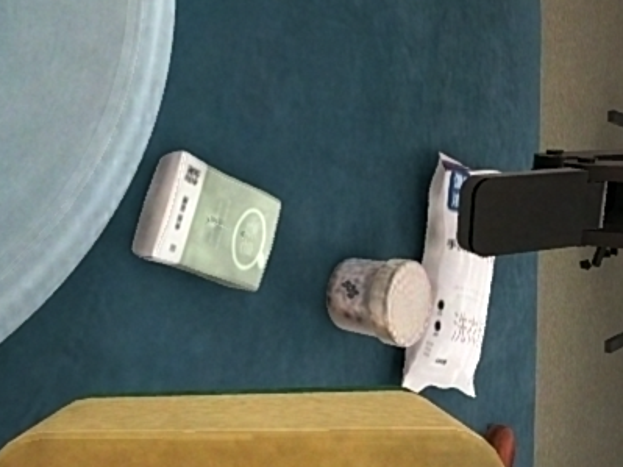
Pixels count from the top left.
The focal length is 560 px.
How far into the scene is the jar near <345, 277>, counting from the camera?
Answer:
0.377 m
How far into the scene is the green soap box near <231, 213>, counting from the camera?
Answer:
0.283 m
How far into the scene is the point at <381, 5>, counting from the camera?
Answer:
0.419 m
How far into the scene is the point at <414, 192>, counting from the camera?
Answer:
0.466 m
How far into the scene is the point at <61, 219>, counting from the camera?
Answer:
0.147 m
